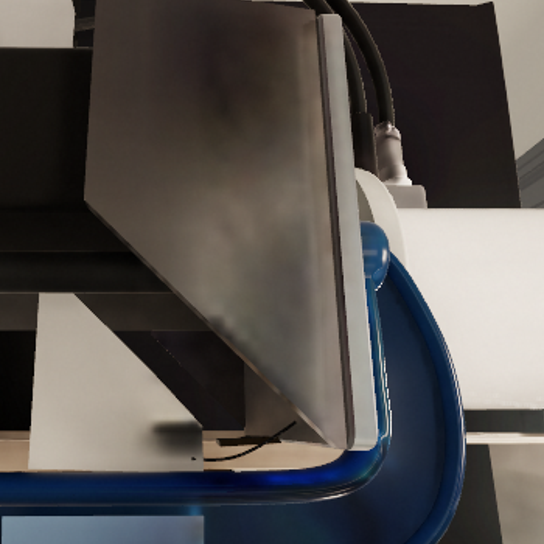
Could you work out the distance between pixel (409, 305) and pixel (394, 265), in centimetres? Digits only.
1.3
How much distance lies between pixel (367, 487) and pixel (359, 195), point to point, in centimetres? Digits only.
9.7
Along the viewing direction, how far away is pixel (359, 195), in centimetres? Digits only.
14.7
how far behind pixel (367, 487), depth-wise, is pixel (409, 305), in centimetres? Digits only.
2.3
